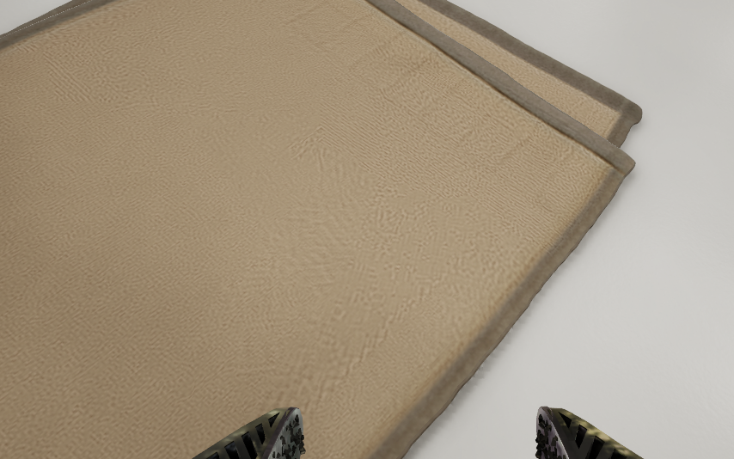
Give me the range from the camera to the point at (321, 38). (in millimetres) about 370 mm
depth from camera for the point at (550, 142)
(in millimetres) about 325 mm
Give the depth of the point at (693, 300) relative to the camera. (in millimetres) about 272 mm
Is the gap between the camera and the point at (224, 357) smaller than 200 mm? no
